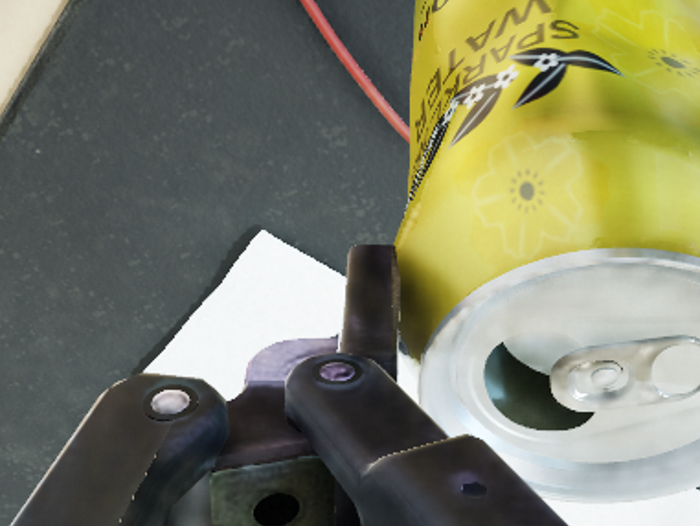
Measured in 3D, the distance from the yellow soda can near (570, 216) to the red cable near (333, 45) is 18.4 cm.
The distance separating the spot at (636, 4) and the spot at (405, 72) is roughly 15.1 cm.
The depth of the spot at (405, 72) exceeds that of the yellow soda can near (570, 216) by 18.1 cm.
